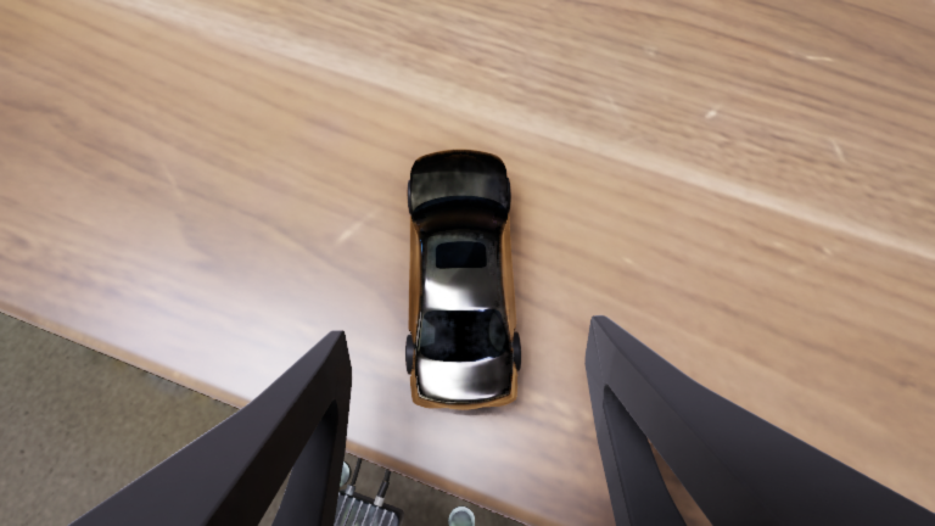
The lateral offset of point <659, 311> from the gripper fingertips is 6cm to the right.
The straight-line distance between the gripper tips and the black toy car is 2cm.
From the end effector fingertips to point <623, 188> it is 8cm.
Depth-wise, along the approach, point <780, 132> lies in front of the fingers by 8cm.
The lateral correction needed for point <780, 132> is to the right.
